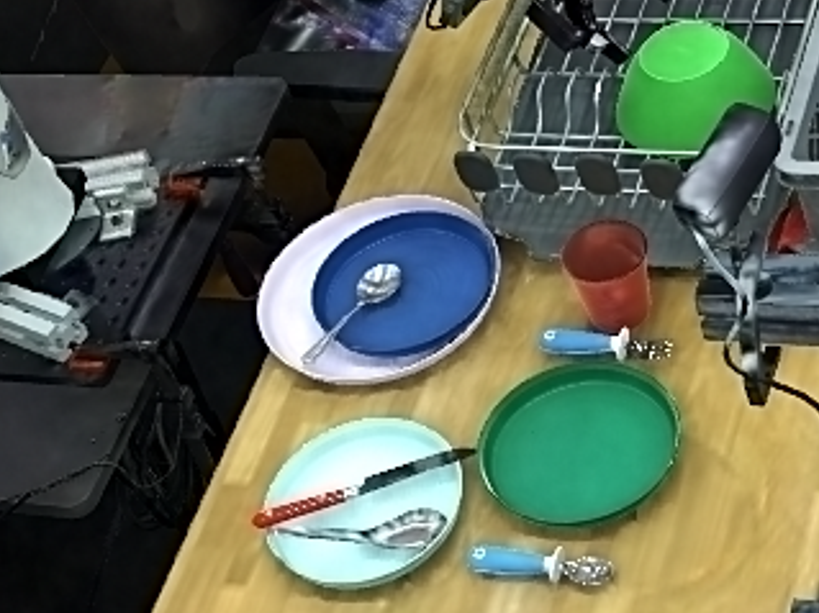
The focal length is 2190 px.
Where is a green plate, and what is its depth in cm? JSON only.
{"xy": [560, 450], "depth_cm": 196.4}
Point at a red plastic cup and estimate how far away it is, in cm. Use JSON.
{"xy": [614, 268], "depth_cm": 206.3}
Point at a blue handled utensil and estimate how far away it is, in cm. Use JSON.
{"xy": [525, 565], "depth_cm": 187.1}
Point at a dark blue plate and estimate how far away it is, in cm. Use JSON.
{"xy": [463, 275], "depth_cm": 214.3}
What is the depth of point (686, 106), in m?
2.08
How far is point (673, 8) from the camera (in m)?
2.27
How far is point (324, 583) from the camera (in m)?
1.92
